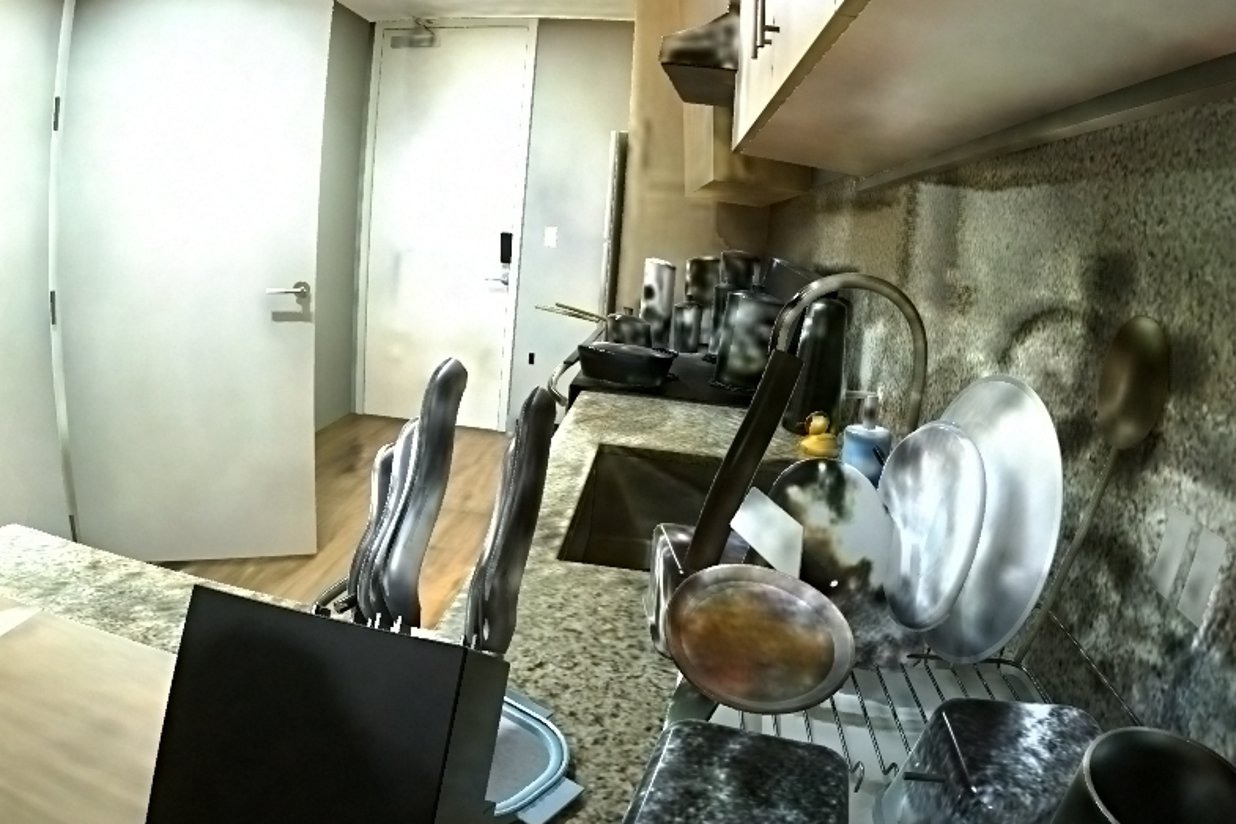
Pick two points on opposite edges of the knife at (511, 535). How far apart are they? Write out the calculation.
Real span ≈ 12.6 cm
Edge pixels: (488, 651), (543, 387)
Span in pixels = sqrt((543 - 488)^2 + (651 - 387)^2) = 270 px
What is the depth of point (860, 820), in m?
0.426
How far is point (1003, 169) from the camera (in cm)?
76.0
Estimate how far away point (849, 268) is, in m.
1.582
